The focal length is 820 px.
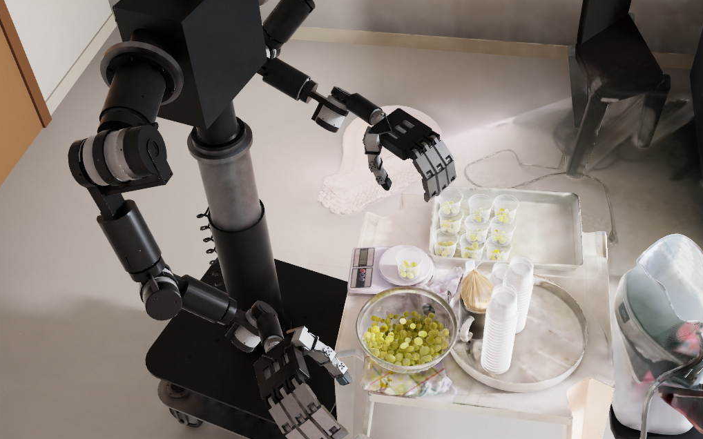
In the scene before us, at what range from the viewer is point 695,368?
199.9cm

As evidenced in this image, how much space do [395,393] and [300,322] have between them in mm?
656

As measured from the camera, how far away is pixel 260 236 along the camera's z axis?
7.417 ft

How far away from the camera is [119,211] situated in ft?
5.298

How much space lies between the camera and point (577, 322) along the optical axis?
2186 mm

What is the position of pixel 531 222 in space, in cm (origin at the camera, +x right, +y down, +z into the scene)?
(53.6, 0.9, 244.8)

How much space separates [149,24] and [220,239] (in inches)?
28.36

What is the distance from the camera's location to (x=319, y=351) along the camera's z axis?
67.30 inches

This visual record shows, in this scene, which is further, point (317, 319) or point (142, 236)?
point (317, 319)

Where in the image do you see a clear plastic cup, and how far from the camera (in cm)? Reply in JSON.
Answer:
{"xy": [416, 255], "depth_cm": 226.7}

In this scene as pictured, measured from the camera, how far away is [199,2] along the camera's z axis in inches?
66.31

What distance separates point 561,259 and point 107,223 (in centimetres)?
131.3

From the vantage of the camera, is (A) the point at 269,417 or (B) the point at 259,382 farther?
(A) the point at 269,417

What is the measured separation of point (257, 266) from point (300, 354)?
64.2cm

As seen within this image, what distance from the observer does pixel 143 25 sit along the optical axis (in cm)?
169.0

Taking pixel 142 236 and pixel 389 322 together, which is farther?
pixel 389 322

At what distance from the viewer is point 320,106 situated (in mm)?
2161

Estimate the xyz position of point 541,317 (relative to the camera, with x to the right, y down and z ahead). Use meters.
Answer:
(0.510, 0.264, 2.202)
